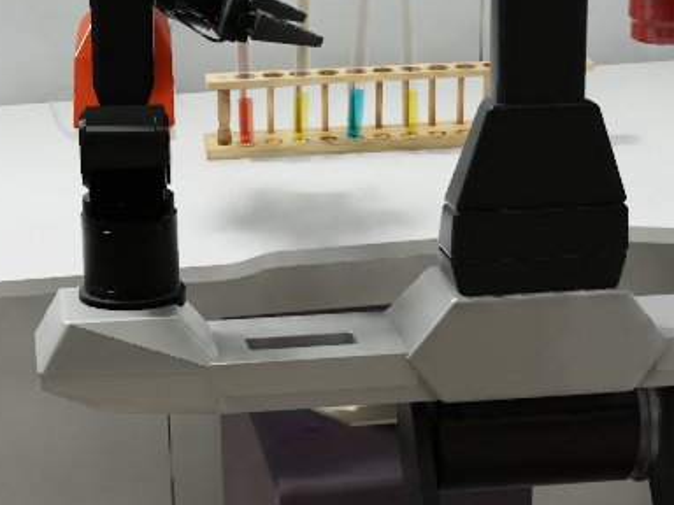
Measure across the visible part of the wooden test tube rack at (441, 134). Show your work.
True size ≈ 9.0 cm
Edge pixels: (344, 68), (348, 154)
Apparent size = √((348 - 344)² + (154 - 68)²) = 86 px
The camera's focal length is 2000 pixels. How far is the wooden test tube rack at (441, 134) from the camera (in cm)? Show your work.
Distance from the camera = focal length × true size / apparent size = 2000 × 9.0 / 86 = 209.3 cm
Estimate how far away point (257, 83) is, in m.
2.083
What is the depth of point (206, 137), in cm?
214.8
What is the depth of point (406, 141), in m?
2.121
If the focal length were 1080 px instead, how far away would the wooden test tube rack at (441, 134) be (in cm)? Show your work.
Distance from the camera = focal length × true size / apparent size = 1080 × 9.0 / 86 = 113.0 cm
